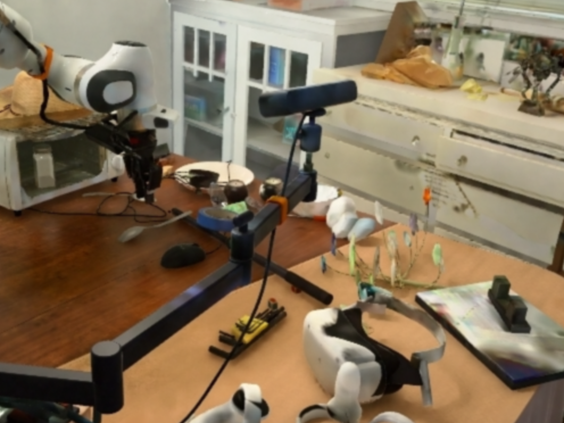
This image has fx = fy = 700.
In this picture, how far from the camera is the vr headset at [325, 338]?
1.10 metres
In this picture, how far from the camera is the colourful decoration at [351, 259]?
1.47 metres
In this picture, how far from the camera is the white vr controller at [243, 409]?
0.97 metres
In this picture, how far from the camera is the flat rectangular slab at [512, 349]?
1.24 metres
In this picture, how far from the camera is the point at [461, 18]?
2.76 metres
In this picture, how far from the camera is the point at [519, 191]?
2.43 metres
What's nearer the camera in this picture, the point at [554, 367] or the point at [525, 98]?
the point at [554, 367]
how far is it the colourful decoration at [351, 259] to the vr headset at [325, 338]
0.39 metres
